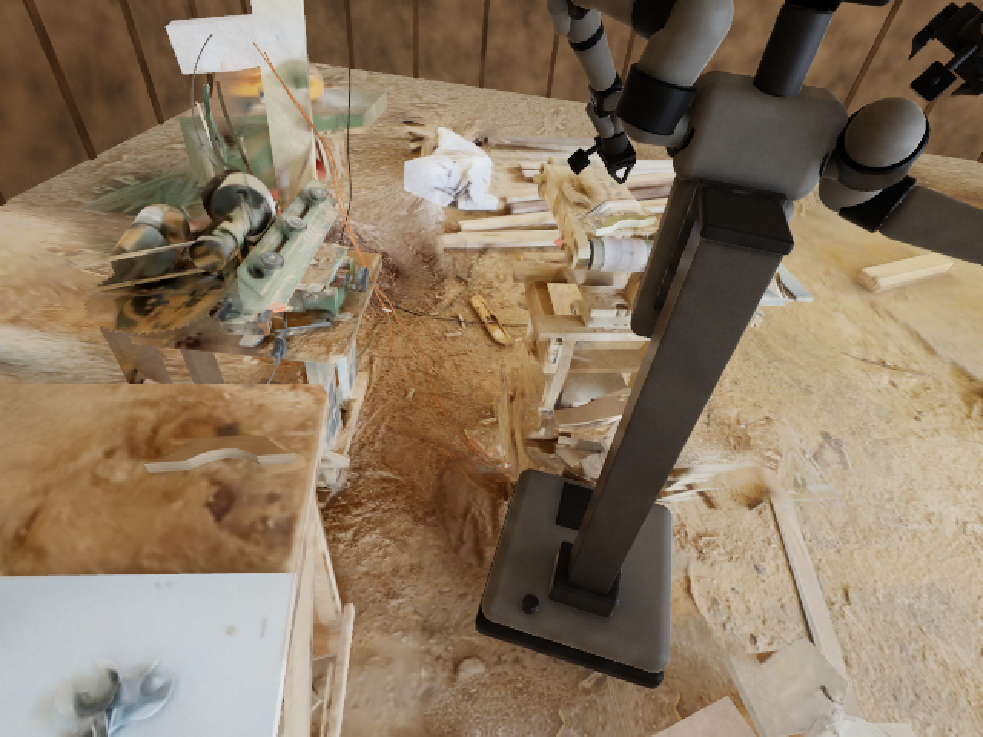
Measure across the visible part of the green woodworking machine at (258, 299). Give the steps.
True size ≈ 65.2 cm
Edges: (126, 230), (356, 351)
Apparent size = sqrt((356 - 126)^2 + (351 - 230)^2) = 260 px
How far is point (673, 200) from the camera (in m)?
0.794
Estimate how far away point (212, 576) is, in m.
0.593
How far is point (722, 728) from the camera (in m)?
1.013
